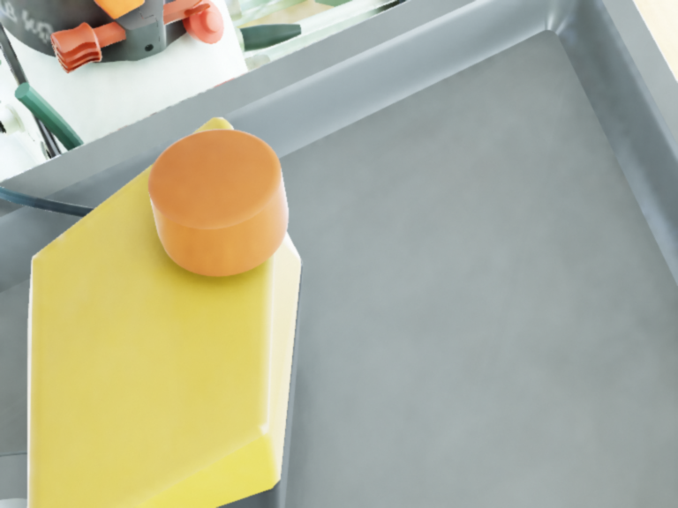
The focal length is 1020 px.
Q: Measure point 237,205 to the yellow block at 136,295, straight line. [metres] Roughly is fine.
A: Approx. 0.05 m
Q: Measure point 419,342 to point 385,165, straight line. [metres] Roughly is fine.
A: Approx. 0.10 m
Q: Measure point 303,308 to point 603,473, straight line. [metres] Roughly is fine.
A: Approx. 0.14 m
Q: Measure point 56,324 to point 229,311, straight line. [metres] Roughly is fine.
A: Approx. 0.05 m
